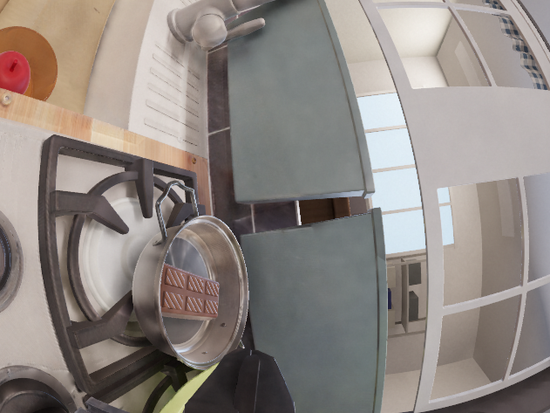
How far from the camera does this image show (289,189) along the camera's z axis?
190 millimetres

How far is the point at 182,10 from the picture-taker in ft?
0.623

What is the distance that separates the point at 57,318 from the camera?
7.1cm

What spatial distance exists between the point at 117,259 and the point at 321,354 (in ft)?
0.564

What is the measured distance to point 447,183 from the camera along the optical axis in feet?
0.604

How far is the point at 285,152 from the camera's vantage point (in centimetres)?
19.3

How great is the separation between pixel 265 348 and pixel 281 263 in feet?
0.295

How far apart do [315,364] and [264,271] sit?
0.317 feet

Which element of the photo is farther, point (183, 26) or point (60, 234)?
point (183, 26)

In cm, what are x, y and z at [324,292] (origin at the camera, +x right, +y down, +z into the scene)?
(3.9, 6.7, 17.6)

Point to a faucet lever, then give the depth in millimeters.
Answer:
(217, 33), 192 millimeters

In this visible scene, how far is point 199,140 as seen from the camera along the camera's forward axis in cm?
24.9

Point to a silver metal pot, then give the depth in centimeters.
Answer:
[216, 242], 17.5 centimeters

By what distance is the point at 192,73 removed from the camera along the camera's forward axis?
0.790ft

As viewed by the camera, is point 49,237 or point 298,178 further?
point 298,178

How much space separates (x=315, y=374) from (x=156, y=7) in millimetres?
398

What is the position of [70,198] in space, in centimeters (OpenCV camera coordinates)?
(-9.5, -0.4, 8.2)

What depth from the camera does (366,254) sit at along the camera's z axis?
162mm

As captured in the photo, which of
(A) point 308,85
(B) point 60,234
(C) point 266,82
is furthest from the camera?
(C) point 266,82
